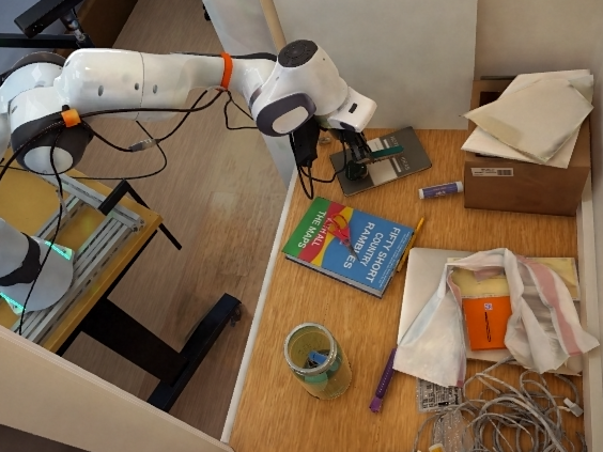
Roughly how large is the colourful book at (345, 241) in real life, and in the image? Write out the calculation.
Real size ~ 23.8 cm
Edge pixels: (299, 222), (398, 264)
Size in pixels = sqrt((398 - 299)**2 + (264 - 222)**2) = 108 px
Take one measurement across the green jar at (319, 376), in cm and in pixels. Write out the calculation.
Real size ~ 9.2 cm
Edge pixels: (303, 387), (347, 359)
Size in pixels = sqrt((347 - 303)**2 + (387 - 359)**2) = 52 px
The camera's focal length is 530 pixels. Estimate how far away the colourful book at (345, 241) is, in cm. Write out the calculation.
Distance = focal length * real size / size in pixels = 530 * 23.8 / 108 = 116.8 cm
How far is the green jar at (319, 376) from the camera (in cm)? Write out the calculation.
Distance = focal length * real size / size in pixels = 530 * 9.2 / 52 = 93.8 cm
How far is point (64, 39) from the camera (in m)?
1.11
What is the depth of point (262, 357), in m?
1.07
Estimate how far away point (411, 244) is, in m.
1.11
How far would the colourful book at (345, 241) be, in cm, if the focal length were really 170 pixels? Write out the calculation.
Distance = focal length * real size / size in pixels = 170 * 23.8 / 108 = 37.5 cm
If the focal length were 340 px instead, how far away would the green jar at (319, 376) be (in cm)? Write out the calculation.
Distance = focal length * real size / size in pixels = 340 * 9.2 / 52 = 60.2 cm
